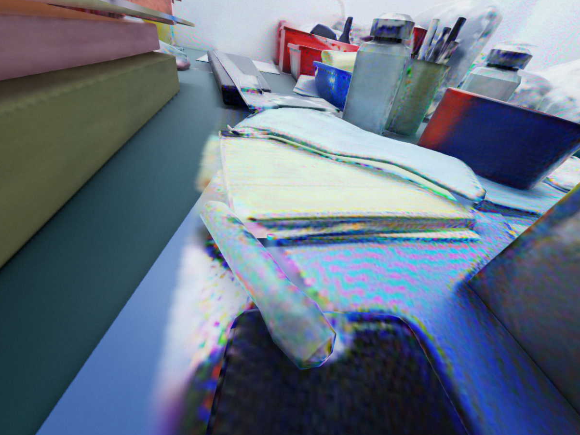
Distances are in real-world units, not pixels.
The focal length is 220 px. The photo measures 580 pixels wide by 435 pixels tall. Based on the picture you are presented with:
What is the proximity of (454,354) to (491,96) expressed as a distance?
16.60 inches

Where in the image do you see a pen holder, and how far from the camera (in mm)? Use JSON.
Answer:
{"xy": [430, 75], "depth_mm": 327}

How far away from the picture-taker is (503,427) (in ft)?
0.250

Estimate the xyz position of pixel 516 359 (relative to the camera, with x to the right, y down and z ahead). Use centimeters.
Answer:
(10.0, 6.3, 9.7)

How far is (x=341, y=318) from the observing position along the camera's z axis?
87 mm

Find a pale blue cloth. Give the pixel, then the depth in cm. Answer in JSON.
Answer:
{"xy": [382, 149], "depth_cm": 22.3}

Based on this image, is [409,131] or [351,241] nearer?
[351,241]

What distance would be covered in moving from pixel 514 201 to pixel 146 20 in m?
1.099

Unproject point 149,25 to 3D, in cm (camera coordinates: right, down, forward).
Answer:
(-18.7, -25.4, 29.3)

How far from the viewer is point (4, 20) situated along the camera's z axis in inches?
4.60

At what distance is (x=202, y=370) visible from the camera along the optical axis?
7.4cm

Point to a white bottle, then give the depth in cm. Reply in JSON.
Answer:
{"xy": [382, 73], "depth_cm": 29.3}

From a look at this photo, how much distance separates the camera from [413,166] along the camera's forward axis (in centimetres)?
19.4

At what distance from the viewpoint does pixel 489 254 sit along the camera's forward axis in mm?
154

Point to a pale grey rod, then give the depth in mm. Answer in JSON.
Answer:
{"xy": [286, 301], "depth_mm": 73}

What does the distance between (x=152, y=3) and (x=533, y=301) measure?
0.416m

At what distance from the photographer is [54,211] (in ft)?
0.384

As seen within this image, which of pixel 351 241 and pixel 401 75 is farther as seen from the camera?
pixel 401 75

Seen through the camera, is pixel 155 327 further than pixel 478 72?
No

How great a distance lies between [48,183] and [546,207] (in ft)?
1.374

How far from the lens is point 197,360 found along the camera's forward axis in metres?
0.076
